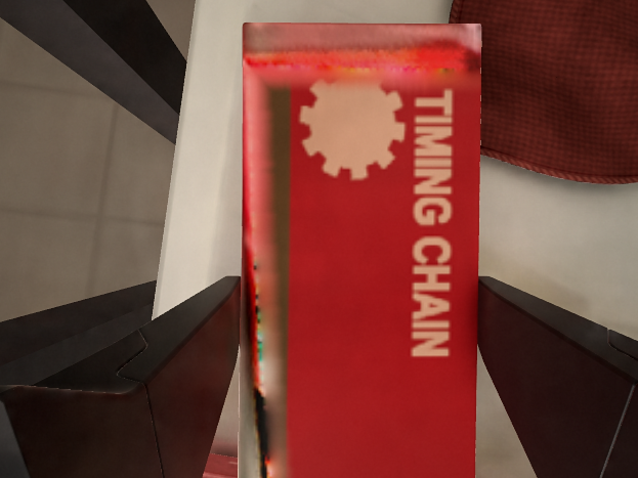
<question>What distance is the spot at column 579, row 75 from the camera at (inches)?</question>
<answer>6.4 inches</answer>
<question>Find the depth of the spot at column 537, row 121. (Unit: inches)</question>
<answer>6.3 inches</answer>
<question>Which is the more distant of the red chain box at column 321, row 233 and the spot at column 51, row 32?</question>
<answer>The spot at column 51, row 32</answer>
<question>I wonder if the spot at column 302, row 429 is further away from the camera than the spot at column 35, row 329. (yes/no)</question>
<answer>No</answer>
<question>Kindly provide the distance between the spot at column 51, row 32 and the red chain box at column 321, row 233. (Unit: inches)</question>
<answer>31.0 inches</answer>
